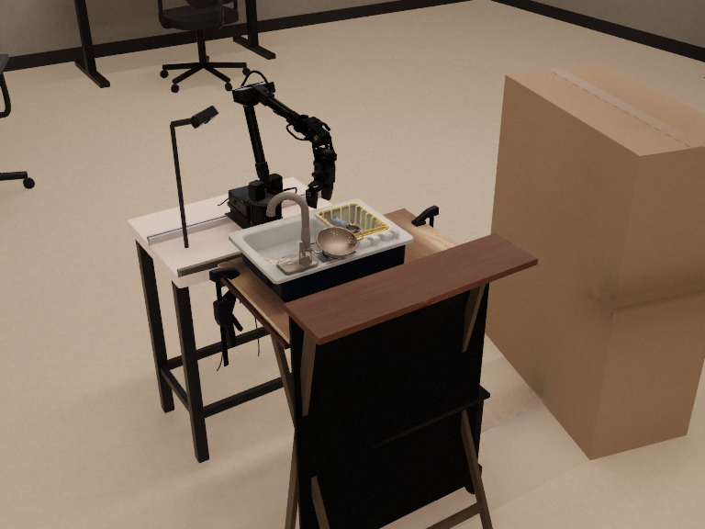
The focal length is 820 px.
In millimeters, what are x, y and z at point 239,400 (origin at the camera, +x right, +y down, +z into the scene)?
(-348, 419, 2506)

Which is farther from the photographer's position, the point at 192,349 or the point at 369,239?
the point at 192,349

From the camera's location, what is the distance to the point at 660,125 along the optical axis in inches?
87.72

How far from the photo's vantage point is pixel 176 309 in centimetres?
225.1

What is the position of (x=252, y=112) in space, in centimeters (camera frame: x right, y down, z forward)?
(-26.1, -39.8, 213.8)

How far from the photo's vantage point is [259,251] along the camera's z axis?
81.59 inches

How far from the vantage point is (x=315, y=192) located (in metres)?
1.993

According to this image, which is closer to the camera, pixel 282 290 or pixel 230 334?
pixel 282 290

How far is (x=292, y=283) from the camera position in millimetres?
1872

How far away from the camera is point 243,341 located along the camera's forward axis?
2.784 metres

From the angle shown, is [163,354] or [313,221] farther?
[163,354]

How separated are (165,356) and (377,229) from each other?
95.7 centimetres

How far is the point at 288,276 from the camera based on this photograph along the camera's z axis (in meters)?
1.855

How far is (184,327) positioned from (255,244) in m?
0.376

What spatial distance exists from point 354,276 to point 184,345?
2.007ft

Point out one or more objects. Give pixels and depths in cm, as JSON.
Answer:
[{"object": "metal colander", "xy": [336, 245], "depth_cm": 196.3}, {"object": "yellow dish rack", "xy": [381, 223], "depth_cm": 207.4}]

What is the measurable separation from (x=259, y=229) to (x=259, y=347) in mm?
973

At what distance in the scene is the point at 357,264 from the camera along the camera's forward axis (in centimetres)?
195.4
